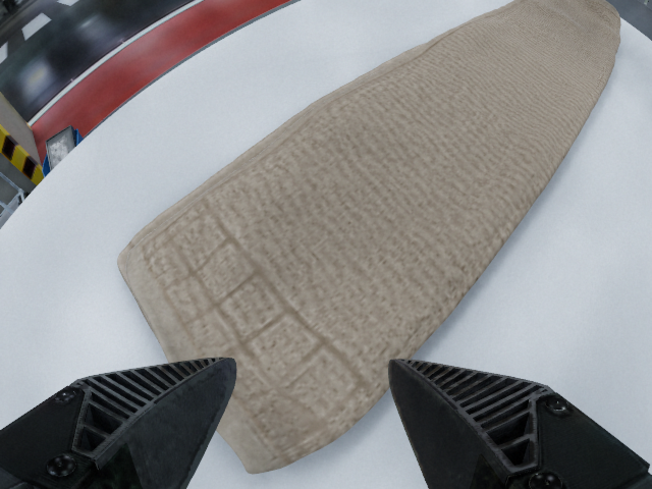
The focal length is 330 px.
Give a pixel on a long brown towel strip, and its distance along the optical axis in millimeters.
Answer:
(304, 239), 181 millimeters

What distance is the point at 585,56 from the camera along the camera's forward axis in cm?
26.9

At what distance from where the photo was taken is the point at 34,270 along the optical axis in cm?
19.5

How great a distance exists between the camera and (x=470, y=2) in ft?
1.073

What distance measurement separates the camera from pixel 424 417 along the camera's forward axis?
0.231 ft

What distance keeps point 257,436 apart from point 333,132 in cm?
18.2

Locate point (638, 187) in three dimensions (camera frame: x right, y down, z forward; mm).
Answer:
(283, -51, 200)

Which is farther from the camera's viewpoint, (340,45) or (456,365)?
(340,45)

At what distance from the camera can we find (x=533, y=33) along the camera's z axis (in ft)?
0.923

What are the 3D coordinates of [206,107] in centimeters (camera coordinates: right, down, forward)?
(-10.1, -11.6, 24.9)

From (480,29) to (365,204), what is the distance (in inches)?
9.96

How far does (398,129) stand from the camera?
0.211m

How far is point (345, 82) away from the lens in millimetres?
252

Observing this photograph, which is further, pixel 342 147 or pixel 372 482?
pixel 342 147

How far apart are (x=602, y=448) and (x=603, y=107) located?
374mm

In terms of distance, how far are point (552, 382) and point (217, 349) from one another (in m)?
0.187

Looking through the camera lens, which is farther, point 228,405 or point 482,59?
point 482,59

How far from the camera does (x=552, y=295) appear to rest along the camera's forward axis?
0.170 m
